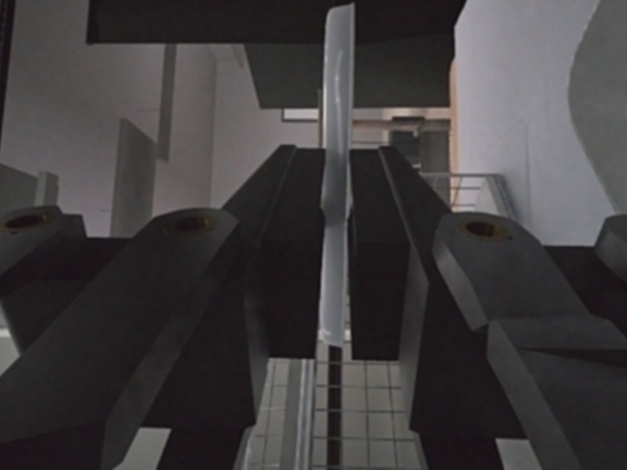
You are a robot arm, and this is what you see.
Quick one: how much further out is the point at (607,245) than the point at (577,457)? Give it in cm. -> 2.5 cm
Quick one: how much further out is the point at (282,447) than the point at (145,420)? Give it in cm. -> 19.5 cm
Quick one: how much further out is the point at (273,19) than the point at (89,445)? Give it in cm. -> 139.7 cm
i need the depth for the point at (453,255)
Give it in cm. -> 4.1 cm
